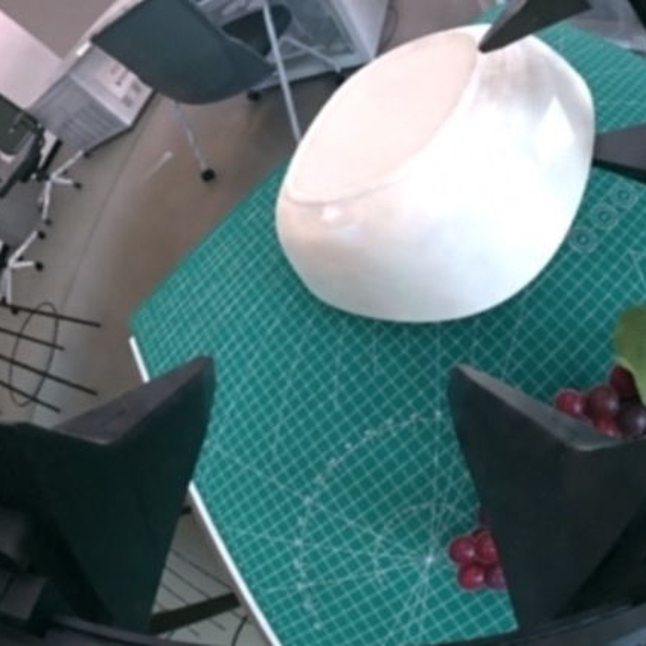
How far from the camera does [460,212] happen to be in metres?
0.164

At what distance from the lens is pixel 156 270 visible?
5.362ft

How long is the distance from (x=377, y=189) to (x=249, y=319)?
187mm

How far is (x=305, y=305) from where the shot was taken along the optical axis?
320 mm

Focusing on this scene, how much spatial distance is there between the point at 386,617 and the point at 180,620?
48.5 centimetres

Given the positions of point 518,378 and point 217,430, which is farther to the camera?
point 217,430

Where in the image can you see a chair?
(217, 70)

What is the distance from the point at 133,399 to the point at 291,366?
0.235 metres

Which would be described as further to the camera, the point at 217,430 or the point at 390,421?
the point at 217,430

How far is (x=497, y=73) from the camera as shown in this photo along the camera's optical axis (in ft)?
0.540

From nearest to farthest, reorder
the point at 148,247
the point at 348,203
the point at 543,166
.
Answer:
the point at 543,166, the point at 348,203, the point at 148,247

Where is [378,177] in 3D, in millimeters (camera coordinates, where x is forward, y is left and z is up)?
(188, -27, 71)

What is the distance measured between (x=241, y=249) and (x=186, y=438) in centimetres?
30.9

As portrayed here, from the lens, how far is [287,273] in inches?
13.38

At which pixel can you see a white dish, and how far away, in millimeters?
(434, 118), 180 millimeters

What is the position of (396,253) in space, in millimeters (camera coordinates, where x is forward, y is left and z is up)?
(186, -35, 33)

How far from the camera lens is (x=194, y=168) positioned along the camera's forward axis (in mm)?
1802

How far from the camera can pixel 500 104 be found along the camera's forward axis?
159 mm

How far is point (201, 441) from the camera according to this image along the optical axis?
95 mm
